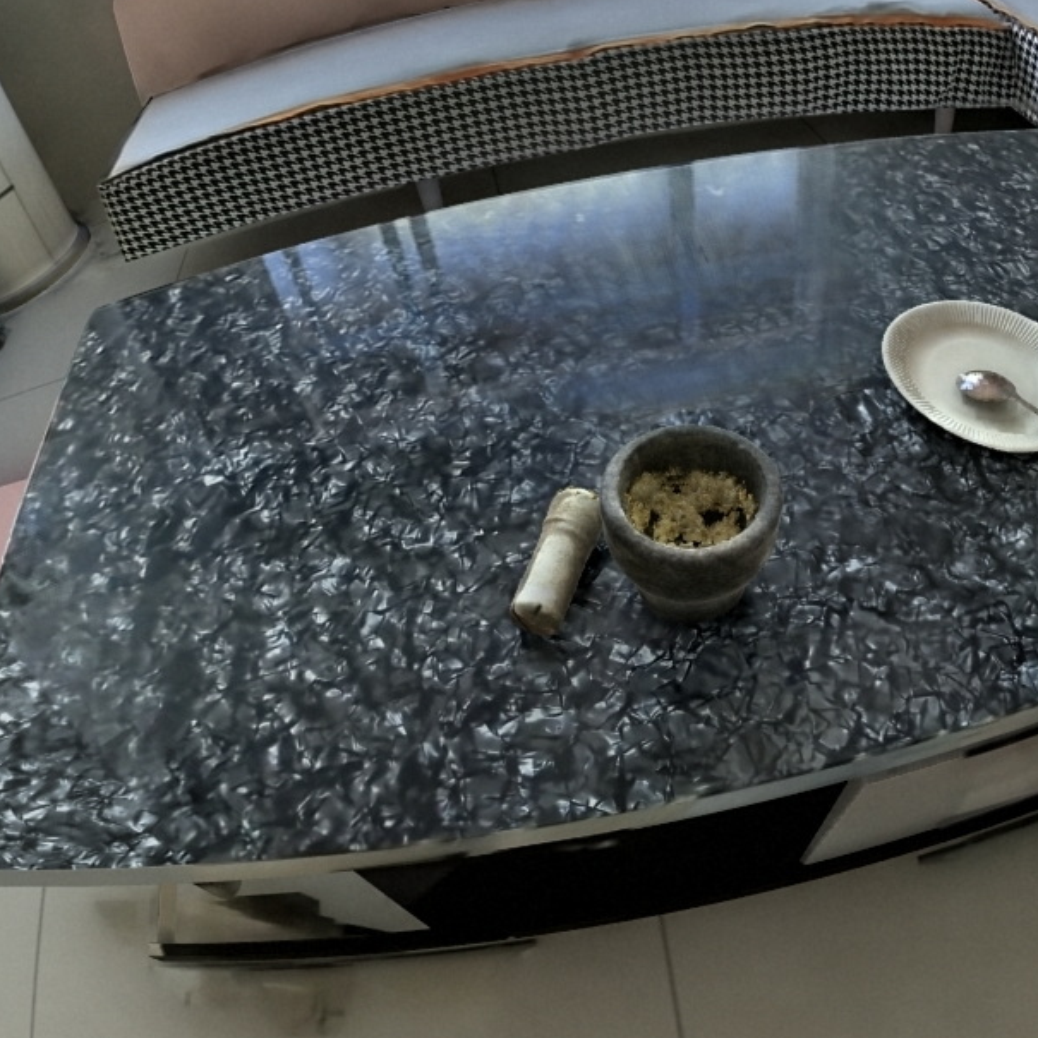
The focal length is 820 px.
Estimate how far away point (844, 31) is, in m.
1.247
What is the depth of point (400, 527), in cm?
61.6
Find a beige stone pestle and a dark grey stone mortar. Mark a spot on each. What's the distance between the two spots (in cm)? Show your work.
Beige stone pestle: at (551, 585), depth: about 51.4 cm
Dark grey stone mortar: at (645, 472), depth: about 50.1 cm
Difference in the image plane: about 9.1 cm
Depth difference = 51.4 - 50.1 = 1.3 cm
Total distance = sqrt(difference in the image plane^2 + depth difference^2) = sqrt(9.1^2 + 1.3^2) = 9.2 cm
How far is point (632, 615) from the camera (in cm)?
52.6
